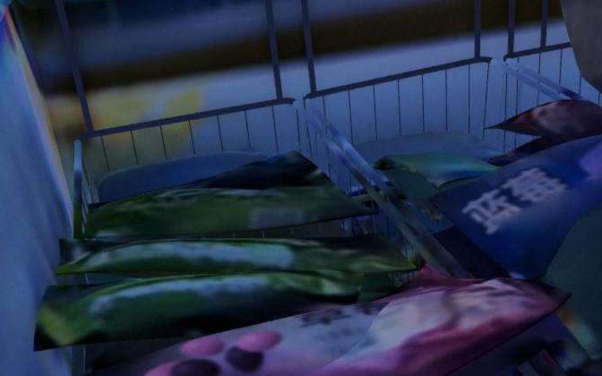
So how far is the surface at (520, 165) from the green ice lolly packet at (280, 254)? About 135 mm
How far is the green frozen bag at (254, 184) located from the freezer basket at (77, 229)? About 112 mm
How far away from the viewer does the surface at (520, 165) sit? About 359 mm
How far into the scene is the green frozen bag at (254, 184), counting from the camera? About 433 mm
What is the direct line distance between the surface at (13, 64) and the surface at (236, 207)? About 165 mm
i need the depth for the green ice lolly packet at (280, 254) About 355 mm
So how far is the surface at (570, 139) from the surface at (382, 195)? About 120 mm
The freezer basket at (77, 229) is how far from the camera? About 403 mm
